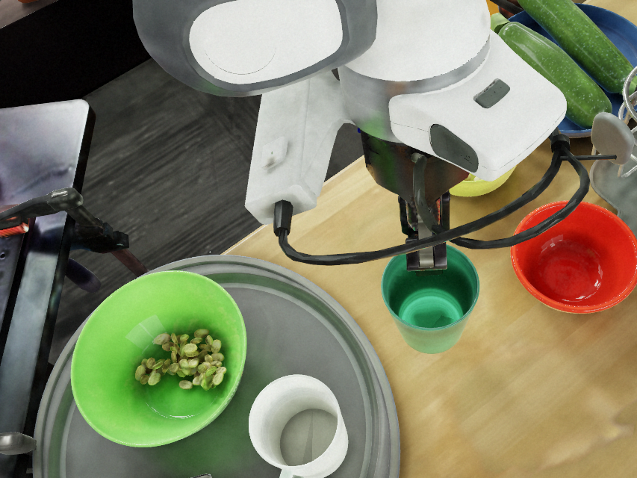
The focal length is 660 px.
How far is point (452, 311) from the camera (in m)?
0.578
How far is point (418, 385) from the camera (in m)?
0.594
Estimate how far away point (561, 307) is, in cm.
55.5
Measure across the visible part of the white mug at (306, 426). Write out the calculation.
Actual size ~ 7.5 cm
Endpoints: (248, 426), (345, 426)
Apparent size = 345 - 248 = 97 px
